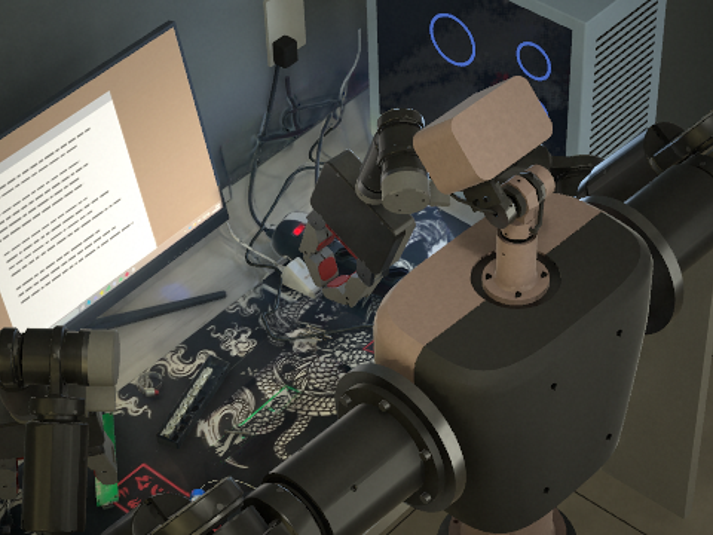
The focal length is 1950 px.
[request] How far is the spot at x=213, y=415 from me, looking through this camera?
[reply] 2.66 metres
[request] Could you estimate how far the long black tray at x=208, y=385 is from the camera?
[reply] 2.69 metres
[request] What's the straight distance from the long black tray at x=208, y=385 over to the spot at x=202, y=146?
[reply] 0.34 metres
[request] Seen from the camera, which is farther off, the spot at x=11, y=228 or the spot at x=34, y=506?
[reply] the spot at x=11, y=228
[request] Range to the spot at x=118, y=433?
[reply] 2.64 metres
